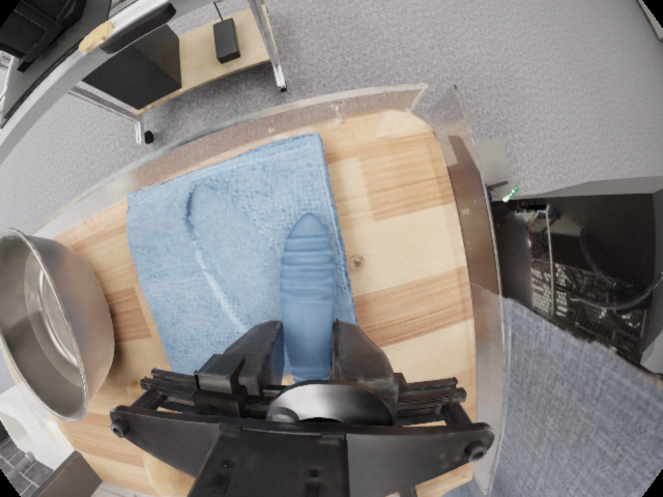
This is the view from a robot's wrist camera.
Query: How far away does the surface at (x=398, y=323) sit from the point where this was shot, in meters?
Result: 0.128 m
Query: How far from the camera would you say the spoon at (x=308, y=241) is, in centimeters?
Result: 10.3 cm
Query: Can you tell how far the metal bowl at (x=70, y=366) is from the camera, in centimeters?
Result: 12.5 cm
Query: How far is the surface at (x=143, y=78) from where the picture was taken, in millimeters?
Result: 463 mm
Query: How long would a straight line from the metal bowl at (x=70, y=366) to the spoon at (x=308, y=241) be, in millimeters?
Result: 208 mm
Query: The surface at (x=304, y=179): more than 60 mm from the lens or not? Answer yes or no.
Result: yes
